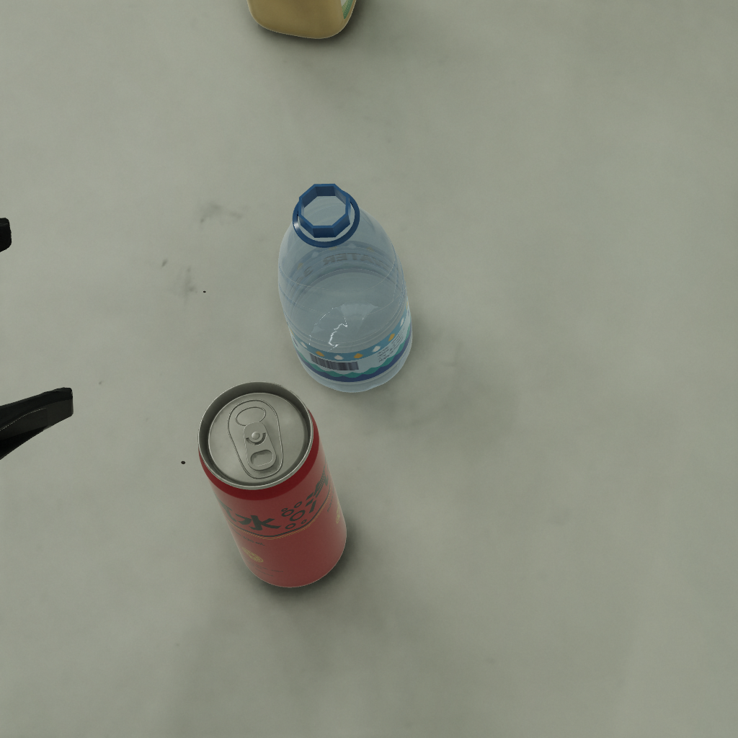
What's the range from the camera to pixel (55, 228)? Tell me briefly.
Roughly 120.9 centimeters.
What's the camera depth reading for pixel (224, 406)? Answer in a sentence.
I'd say 99.6 centimeters.
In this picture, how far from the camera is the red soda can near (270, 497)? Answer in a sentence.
Its depth is about 98.2 centimeters.
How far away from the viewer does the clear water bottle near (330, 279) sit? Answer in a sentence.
The clear water bottle near (330, 279) sits about 103.9 centimeters away.
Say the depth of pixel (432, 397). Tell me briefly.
Roughly 114.5 centimeters.
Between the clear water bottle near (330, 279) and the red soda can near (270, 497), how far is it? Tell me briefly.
Straight line: 12.1 centimeters.
